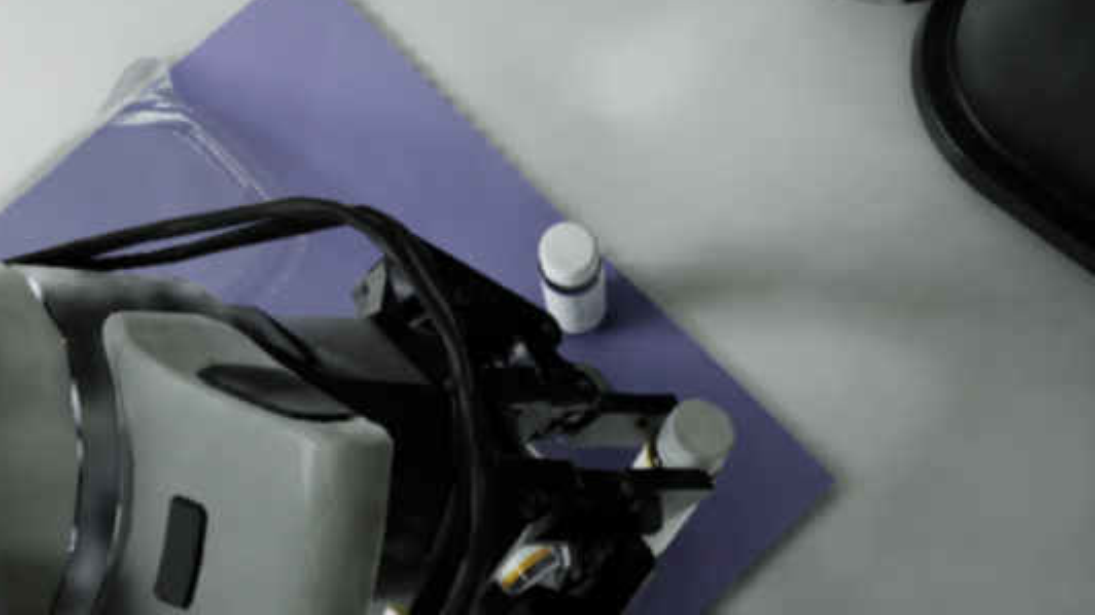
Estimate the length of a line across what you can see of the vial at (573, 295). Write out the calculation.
Actual span ≈ 2.3 cm
Edge pixels: (545, 297), (605, 293)
Span in pixels = √((605 - 545)² + (297 - 293)²) = 60 px
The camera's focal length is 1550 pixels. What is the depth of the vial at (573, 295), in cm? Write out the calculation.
Distance from the camera = focal length · actual span / span in pixels = 1550 · 2.3 / 60 = 59.4 cm
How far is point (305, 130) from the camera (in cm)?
67.9
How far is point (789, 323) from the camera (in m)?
0.626
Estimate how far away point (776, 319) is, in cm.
62.7
